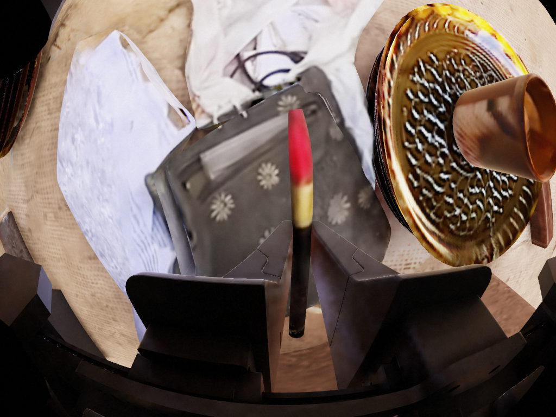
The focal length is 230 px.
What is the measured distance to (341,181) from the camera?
0.459 feet

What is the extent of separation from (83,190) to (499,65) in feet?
1.15

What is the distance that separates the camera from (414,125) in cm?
12.4

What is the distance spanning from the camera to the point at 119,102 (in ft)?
0.40

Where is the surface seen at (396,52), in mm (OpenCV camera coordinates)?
(64, -85, 97)

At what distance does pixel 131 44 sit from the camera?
12.1cm

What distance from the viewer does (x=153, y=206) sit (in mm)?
135

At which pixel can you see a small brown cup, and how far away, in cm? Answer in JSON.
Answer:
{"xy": [488, 124], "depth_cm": 8.9}

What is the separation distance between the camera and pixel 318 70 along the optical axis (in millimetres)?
121

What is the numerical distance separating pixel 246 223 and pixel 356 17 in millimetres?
159

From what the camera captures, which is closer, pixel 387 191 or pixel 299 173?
pixel 299 173

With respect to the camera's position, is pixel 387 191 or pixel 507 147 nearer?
pixel 507 147

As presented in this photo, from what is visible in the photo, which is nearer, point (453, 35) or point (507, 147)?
point (507, 147)

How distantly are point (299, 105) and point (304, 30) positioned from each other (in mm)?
61

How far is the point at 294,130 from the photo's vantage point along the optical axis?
0.09 meters

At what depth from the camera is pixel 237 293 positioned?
3.7 cm

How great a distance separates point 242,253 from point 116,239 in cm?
9.6

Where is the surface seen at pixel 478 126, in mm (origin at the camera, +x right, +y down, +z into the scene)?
(120, -49, 98)
